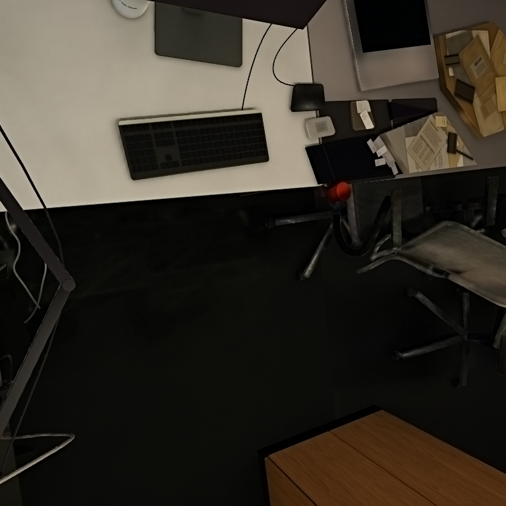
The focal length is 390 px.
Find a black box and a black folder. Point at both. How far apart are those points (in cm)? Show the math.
Black box: at (313, 97), depth ≈ 129.4 cm
Black folder: at (348, 167), depth ≈ 136.4 cm
Difference in the image plane ≈ 26.2 cm
Depth difference = 136.4 − 129.4 = 7.0 cm
Straight-line distance = √(difference in the image plane² + depth difference²) = √(26.2² + 7.0²) = 27.1 cm
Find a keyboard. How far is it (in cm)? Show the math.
Pixel: (170, 145)
Edge pixels: (189, 114), (197, 171)
Size in pixels = √((197 − 189)² + (171 − 114)²) = 58 px
Actual size ≈ 16.7 cm
Depth = focal length × actual size ÷ size in pixels = 390 × 16.7 ÷ 58 = 112.3 cm
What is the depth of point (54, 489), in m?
1.878
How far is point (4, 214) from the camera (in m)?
1.749
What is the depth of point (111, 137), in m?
1.084
